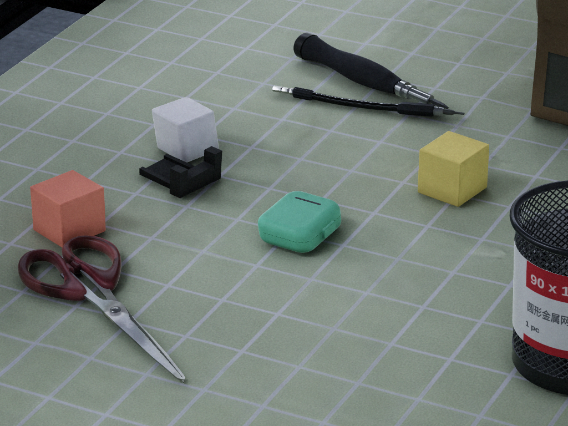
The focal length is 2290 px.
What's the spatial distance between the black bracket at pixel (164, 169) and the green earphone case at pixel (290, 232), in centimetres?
approx. 14 cm
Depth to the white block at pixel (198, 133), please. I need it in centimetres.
approx. 159 cm
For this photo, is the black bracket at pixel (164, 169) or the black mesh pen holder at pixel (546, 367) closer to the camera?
the black mesh pen holder
